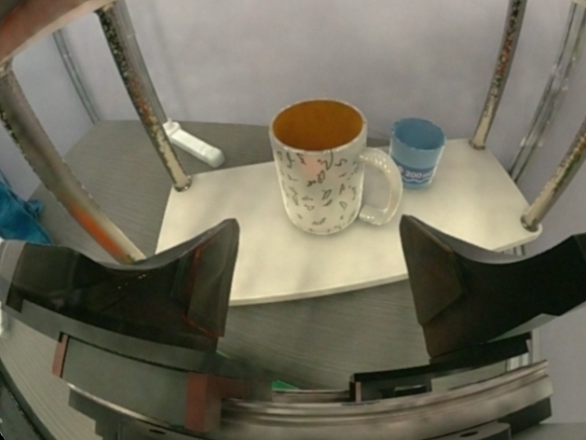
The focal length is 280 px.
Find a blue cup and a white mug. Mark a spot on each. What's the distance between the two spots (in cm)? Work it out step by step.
Blue cup: at (419, 140), depth ~ 34.8 cm
White mug: at (320, 153), depth ~ 21.3 cm
Offset in the image plane ~ 14.0 cm
Depth offset = 34.8 - 21.3 = 13.5 cm
Distance = sqrt(offset in the image plane**2 + depth offset**2) = sqrt(14.0**2 + 13.5**2) = 19.4 cm
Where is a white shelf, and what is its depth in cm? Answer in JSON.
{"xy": [483, 216], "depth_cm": 30.3}
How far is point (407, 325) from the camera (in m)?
0.287
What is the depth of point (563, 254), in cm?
3.6
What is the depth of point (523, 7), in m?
0.214
